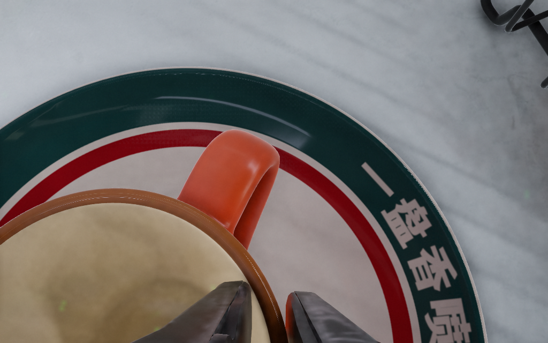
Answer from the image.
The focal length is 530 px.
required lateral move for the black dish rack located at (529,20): right
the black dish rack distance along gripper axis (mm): 131
